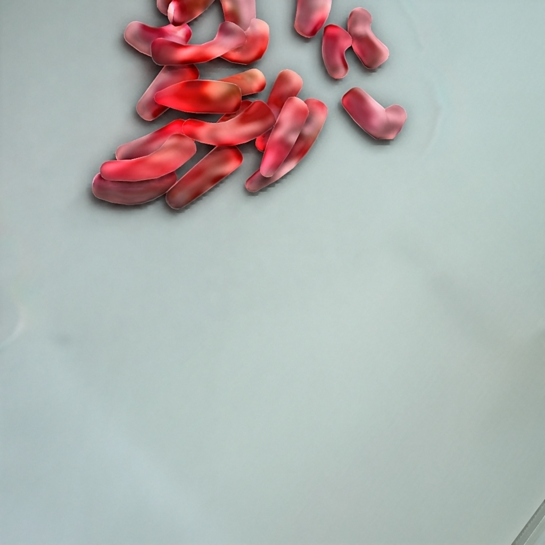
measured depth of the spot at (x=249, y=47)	22.7 inches
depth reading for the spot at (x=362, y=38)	23.6 inches
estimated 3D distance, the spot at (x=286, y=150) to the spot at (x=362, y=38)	2.6 inches
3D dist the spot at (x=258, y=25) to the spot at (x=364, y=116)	2.0 inches
